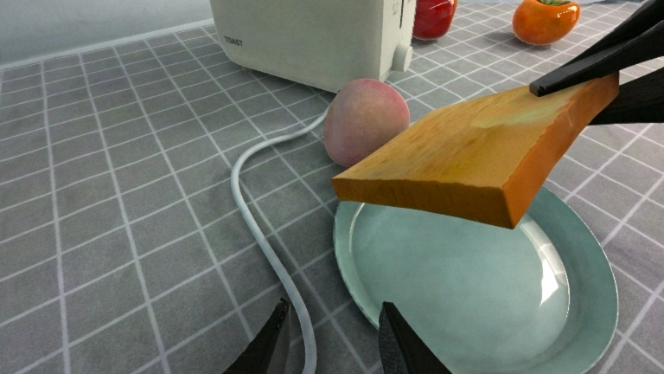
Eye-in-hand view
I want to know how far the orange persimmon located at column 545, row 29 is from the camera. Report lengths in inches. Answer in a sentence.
The orange persimmon located at column 545, row 29 lies at roughly 17.3 in from the camera.

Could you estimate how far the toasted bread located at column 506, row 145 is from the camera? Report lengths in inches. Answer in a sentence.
Seen from the camera, the toasted bread located at column 506, row 145 lies at a depth of 4.6 in.

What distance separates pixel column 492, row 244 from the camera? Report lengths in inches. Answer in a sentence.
Looking through the camera, pixel column 492, row 244 is about 8.7 in away.

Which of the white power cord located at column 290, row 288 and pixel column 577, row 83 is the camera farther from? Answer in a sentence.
Comparing the white power cord located at column 290, row 288 with pixel column 577, row 83, the object at greater depth is the white power cord located at column 290, row 288.

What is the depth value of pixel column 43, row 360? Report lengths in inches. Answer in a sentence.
The range from the camera to pixel column 43, row 360 is 6.8 in.

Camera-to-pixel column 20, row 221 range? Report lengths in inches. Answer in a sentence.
The z-distance from the camera to pixel column 20, row 221 is 9.5 in.

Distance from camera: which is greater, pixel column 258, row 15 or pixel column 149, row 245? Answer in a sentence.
Between pixel column 258, row 15 and pixel column 149, row 245, the more distant from the lens is pixel column 258, row 15.

